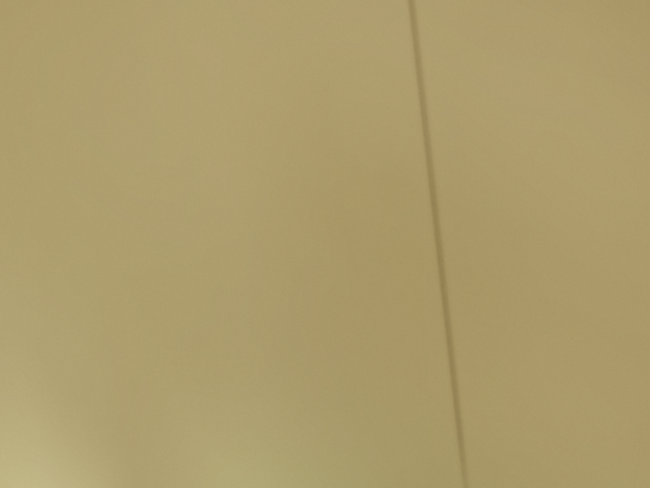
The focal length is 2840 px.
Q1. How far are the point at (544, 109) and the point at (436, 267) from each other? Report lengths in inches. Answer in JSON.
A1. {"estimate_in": 3.0}

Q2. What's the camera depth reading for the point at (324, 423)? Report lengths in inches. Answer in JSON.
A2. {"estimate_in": 33.8}

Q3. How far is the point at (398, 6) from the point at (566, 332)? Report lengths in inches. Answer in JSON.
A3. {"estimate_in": 3.9}

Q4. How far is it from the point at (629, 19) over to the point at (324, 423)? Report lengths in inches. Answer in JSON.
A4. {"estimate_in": 8.5}

